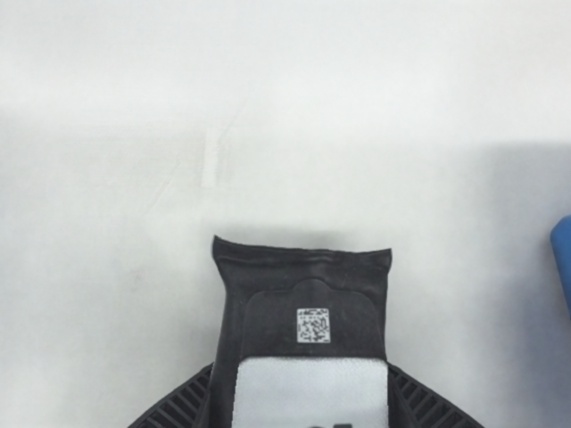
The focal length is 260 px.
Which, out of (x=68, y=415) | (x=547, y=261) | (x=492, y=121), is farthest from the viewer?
(x=492, y=121)

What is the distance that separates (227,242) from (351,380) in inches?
2.84

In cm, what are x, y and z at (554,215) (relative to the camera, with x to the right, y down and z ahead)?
(18.0, 0.1, 17.4)

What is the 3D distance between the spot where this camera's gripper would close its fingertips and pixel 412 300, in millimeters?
81

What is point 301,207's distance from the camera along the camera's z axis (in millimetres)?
174

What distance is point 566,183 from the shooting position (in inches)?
7.12

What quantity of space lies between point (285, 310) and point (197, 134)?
0.142 meters

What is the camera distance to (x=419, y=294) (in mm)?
159

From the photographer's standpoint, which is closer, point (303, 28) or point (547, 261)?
point (547, 261)

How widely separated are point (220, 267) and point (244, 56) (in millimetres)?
174

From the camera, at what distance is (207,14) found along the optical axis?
0.218 m

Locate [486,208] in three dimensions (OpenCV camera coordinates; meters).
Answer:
(0.135, -0.004, 0.175)

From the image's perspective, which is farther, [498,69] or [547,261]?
[498,69]

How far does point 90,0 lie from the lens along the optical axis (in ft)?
0.723

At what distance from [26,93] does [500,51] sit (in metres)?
0.371

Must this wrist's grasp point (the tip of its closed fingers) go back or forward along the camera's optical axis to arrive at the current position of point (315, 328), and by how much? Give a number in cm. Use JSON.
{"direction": "back", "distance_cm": 2.7}

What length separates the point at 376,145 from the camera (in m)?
0.187

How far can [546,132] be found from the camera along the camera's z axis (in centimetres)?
19.2

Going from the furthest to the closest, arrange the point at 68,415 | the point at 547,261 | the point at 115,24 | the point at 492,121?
the point at 115,24, the point at 492,121, the point at 547,261, the point at 68,415

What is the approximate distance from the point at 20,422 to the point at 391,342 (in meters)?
0.207

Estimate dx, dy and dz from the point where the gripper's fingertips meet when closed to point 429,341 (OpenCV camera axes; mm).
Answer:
(78, -1, 28)

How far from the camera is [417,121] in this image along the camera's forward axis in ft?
0.632

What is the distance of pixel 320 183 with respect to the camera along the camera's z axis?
7.02 inches

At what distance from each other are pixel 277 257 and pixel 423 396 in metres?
0.076

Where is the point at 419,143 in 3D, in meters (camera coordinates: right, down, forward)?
(0.097, -0.051, 0.188)

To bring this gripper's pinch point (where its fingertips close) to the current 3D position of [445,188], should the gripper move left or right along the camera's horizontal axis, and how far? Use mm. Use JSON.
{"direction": "right", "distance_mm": 103}
